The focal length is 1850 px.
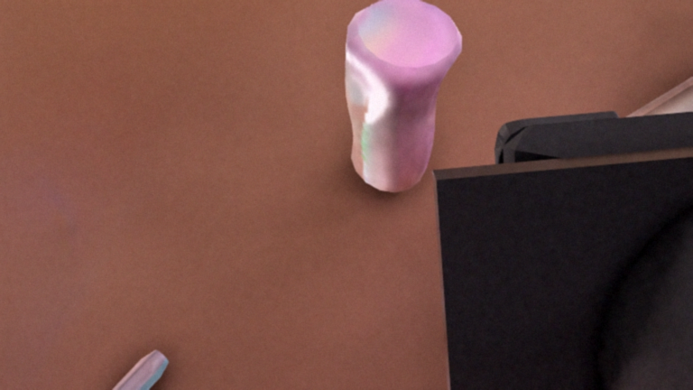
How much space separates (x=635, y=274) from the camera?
10.69 inches

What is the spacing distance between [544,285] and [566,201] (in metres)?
0.013

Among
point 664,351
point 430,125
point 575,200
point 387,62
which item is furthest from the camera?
point 430,125

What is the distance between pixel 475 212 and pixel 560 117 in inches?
1.41

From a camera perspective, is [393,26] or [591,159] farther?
[393,26]

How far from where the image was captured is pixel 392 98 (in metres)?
0.387

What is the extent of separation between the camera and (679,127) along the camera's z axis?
29.4 cm

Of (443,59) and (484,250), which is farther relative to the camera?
(443,59)

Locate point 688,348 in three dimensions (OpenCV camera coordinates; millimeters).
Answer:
(44, 20, 240)

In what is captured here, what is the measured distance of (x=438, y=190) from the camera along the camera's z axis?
0.890 ft

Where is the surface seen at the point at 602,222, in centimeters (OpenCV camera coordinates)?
(3.8, 0.4, 27.4)

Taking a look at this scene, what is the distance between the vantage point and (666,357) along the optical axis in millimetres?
246

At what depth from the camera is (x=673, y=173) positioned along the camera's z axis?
0.894 feet

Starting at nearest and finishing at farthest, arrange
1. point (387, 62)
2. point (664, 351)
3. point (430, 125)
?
point (664, 351) < point (387, 62) < point (430, 125)

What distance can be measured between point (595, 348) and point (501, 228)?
0.024 m

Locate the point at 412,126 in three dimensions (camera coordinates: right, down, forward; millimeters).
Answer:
(14, -15, 402)

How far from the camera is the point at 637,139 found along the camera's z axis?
29.2 centimetres

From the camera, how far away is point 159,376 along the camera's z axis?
420 millimetres

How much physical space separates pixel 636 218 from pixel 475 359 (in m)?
0.032

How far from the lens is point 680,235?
267mm

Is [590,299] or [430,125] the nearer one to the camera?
[590,299]

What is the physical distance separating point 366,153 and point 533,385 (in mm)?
144
